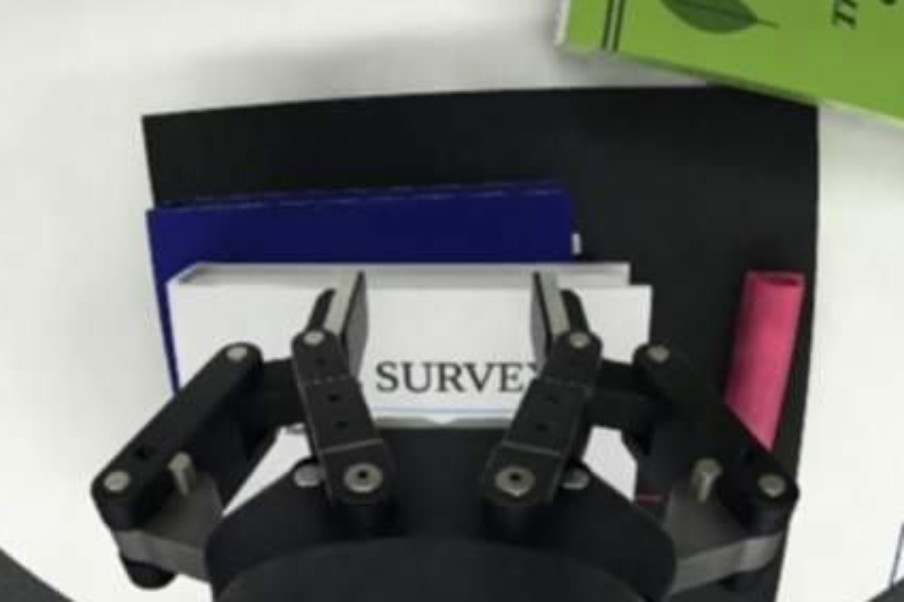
In this image, the blue book at (252, 239) sits on the gripper's left.
For the fingertips to be even with the blue book at (252, 239), the arm must advance 70 millimetres.
